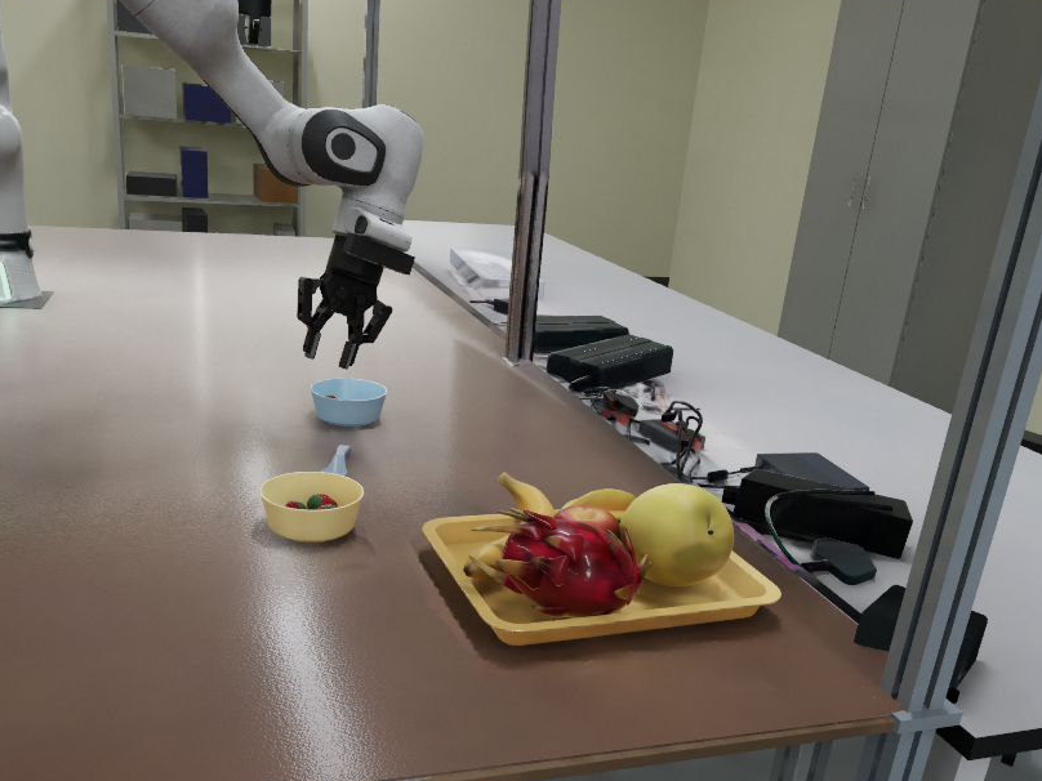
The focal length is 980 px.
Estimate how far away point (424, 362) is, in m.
1.890
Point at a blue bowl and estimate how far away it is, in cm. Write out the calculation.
Position in the image: (355, 406)
Edges: (313, 402), (384, 402)
Size in the image = 384 − 313 = 71 px
Real size ≈ 10.7 cm
Depth = focal length × real size ÷ size in the image = 980 × 10.7 ÷ 71 = 147.7 cm
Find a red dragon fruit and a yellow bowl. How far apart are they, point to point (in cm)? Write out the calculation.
Red dragon fruit: pixel (566, 579), depth ≈ 94.6 cm
Yellow bowl: pixel (271, 499), depth ≈ 115.7 cm
Difference in the image plane ≈ 34.4 cm
Depth difference = 115.7 − 94.6 = 21.1 cm
Straight-line distance = √(difference in the image plane² + depth difference²) = √(34.4² + 21.1²) = 40.4 cm
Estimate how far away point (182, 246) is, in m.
2.851
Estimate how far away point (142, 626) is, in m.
0.921
